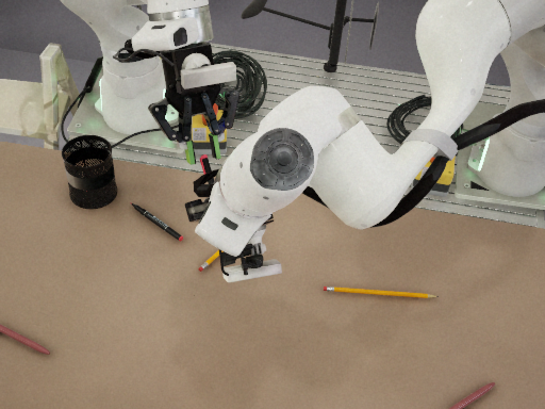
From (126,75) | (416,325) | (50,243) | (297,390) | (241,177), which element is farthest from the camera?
(126,75)

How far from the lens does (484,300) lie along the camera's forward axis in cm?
120.0

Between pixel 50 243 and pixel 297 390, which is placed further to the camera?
pixel 50 243

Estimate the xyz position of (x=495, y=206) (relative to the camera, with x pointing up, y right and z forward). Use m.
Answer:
(-0.003, 0.458, 1.543)

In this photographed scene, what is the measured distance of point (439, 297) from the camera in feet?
3.936

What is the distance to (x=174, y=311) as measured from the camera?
1154mm

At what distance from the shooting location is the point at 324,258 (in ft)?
4.085

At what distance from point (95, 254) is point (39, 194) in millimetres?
177

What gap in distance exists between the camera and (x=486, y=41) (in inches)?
35.68

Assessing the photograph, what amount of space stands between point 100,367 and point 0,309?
0.193m

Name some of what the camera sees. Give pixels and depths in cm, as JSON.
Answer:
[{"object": "black mesh pen holder", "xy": [102, 190], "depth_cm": 127.6}, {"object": "marker", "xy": [153, 218], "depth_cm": 127.3}, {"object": "dusty pink pen", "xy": [464, 401], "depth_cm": 105.9}, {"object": "yellow-orange writing utensil", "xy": [358, 291], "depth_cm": 119.2}]

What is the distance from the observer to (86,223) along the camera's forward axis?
1.273 meters

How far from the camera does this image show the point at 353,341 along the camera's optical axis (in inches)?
44.60

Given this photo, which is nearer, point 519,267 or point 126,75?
point 519,267

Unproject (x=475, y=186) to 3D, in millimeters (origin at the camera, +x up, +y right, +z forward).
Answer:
(36, 419, 1554)

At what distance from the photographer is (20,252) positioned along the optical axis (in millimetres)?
1220

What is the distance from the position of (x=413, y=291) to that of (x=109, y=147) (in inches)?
22.11

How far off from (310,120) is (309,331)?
16.32 inches
